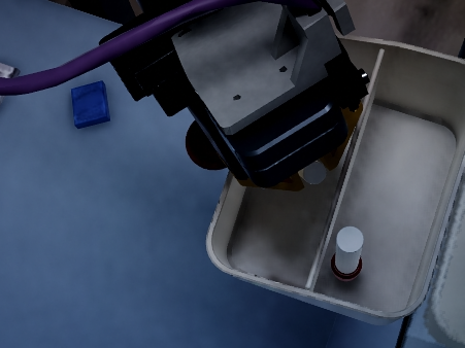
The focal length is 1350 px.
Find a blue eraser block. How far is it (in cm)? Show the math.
Location: (94, 102)
Opposite edges: (87, 84), (92, 125)
Span in pixels = sqrt((92 - 87)^2 + (125 - 84)^2) = 41 px
Real span: about 3.5 cm
Depth = focal length * real span / span in pixels = 1350 * 3.5 / 41 = 115.2 cm
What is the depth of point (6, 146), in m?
1.163
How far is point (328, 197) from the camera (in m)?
0.704
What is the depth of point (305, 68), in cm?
48.4
